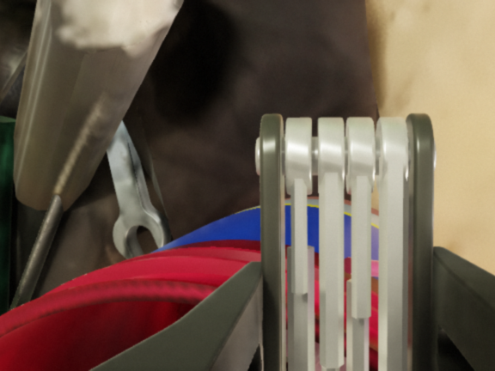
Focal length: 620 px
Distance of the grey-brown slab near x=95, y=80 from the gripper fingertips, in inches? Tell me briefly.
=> 7.3 in from the fingertips.
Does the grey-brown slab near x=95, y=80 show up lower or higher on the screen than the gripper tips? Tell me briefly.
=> The grey-brown slab near x=95, y=80 is higher in the shot.
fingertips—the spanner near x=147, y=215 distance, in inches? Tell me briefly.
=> 10.5 in, roughly.
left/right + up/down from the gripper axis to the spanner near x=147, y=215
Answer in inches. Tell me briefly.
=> Shift 4.0 in to the left and 4.4 in down.
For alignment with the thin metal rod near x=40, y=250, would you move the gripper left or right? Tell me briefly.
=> My answer: left.
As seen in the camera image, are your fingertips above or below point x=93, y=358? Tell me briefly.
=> The fingertips appear above point x=93, y=358 in the camera image.
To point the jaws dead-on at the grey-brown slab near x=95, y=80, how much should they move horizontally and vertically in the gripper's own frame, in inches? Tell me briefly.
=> Move 3.8 in to the left and 0.5 in down.
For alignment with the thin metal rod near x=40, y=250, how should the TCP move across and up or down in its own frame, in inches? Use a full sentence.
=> The gripper should go 6.6 in to the left and 5.4 in down.
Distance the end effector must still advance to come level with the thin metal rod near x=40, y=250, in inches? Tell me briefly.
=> Looks like 8.7 in.
